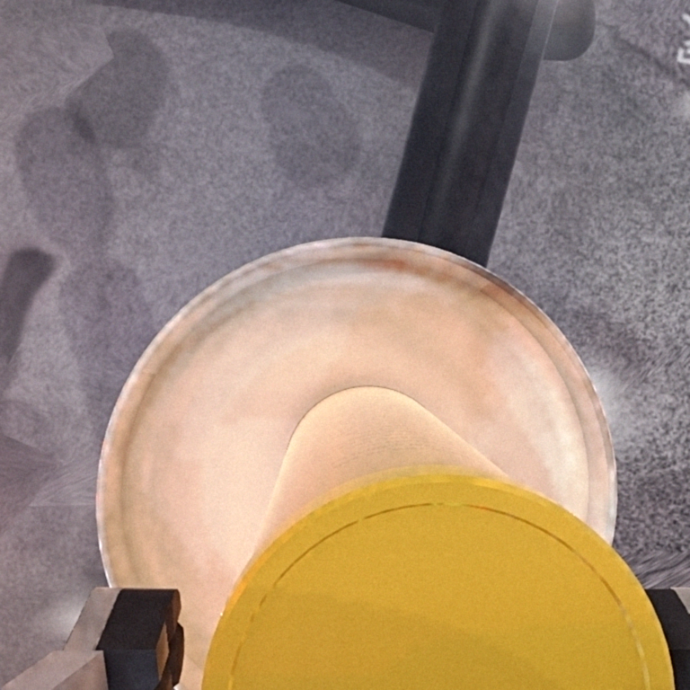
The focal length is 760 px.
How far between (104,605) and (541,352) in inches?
8.58

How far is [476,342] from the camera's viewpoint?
31.2 centimetres

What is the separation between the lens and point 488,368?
0.313 meters

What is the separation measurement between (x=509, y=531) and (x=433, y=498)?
0.041 ft

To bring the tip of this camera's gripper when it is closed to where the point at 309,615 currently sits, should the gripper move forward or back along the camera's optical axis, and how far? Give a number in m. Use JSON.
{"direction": "back", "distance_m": 0.027}

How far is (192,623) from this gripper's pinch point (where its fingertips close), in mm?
194

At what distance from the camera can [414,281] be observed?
1.006ft

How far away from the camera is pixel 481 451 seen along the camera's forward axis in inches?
12.36

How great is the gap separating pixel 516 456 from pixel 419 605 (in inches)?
8.28

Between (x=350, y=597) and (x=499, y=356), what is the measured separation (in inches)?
8.31

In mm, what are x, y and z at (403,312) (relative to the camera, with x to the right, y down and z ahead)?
(24, -13, 311)

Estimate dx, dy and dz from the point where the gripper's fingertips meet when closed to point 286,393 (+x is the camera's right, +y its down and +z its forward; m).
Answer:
(-0.033, -0.029, 0.172)

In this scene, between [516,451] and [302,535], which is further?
[516,451]

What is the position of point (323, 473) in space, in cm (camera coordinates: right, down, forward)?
(-0.4, 2.5, 14.8)

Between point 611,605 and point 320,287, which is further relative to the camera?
point 320,287

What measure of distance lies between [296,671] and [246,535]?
204 millimetres

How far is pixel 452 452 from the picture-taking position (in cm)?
14.9

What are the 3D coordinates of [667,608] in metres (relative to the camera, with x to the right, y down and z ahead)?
(0.054, 0.044, 0.127)

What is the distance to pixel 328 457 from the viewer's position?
163 mm

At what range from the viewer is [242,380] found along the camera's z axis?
12.22 inches

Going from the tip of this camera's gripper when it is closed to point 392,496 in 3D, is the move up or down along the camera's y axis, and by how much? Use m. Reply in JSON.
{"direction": "up", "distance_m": 0.027}

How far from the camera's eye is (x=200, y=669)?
11.93 inches

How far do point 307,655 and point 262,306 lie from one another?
8.11 inches

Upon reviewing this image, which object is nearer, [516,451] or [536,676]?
[536,676]

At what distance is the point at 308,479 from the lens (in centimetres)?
15.3
